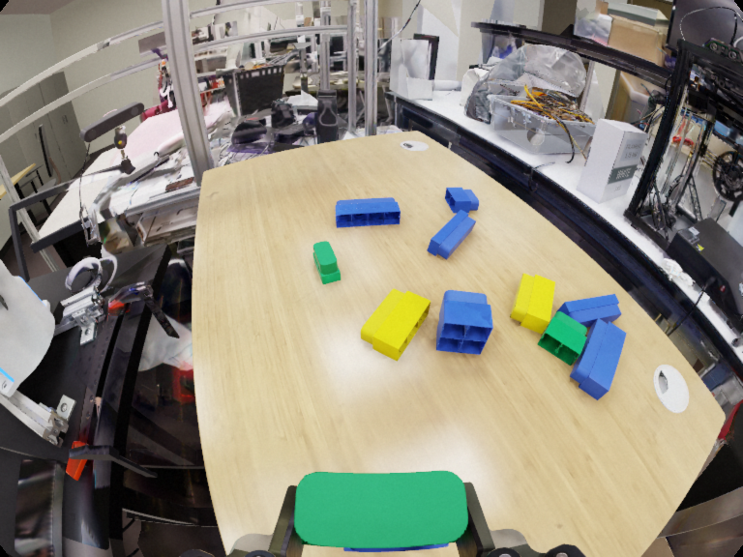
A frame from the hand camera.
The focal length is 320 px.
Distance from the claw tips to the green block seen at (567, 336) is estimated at 388 millimetres.
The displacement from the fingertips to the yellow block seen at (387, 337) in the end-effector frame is 17 millimetres to the right, 1 millimetre up and 280 millimetres forward.
